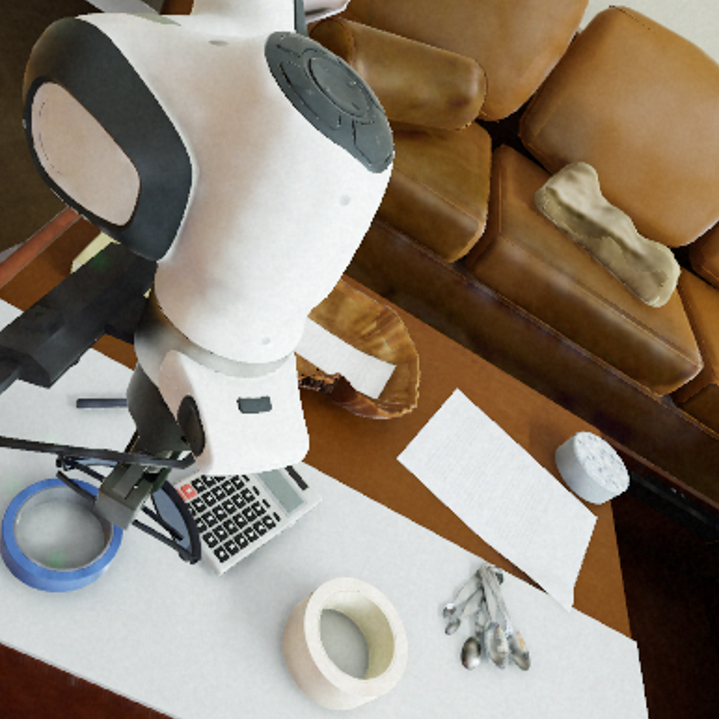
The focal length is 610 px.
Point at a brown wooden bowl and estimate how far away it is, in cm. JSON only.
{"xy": [371, 336], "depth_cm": 86.7}
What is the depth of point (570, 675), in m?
0.693
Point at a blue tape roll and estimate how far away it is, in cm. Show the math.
Location: (32, 574)
Endpoints: (7, 507), (102, 574)
Size in pixels = sqrt((102 - 7)^2 + (574 - 507)^2) = 116 px
True size ≈ 9.1 cm
Depth = focal length * true size / size in pixels = 610 * 9.1 / 116 = 47.9 cm
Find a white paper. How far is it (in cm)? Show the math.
Location: (464, 434)
Endpoints: (426, 424), (581, 565)
Size in pixels = sqrt((581 - 426)^2 + (565 - 424)^2) = 210 px
True size ≈ 28.2 cm
Depth = focal length * true size / size in pixels = 610 * 28.2 / 210 = 81.9 cm
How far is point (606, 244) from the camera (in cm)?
143.8
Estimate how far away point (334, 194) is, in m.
0.254
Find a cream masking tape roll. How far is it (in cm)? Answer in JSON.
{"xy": [364, 604], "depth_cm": 57.6}
